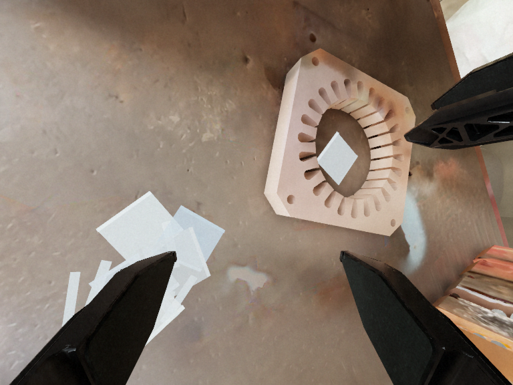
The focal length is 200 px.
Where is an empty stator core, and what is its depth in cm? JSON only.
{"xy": [307, 88], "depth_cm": 14.9}
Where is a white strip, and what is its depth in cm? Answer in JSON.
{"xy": [69, 311], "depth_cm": 11.3}
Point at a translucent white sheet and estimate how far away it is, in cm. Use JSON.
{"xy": [172, 314], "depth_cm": 12.2}
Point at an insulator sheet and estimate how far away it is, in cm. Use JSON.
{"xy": [345, 158], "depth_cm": 18.6}
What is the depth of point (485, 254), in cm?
24.7
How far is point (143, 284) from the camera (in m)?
0.073
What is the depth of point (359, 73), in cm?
16.7
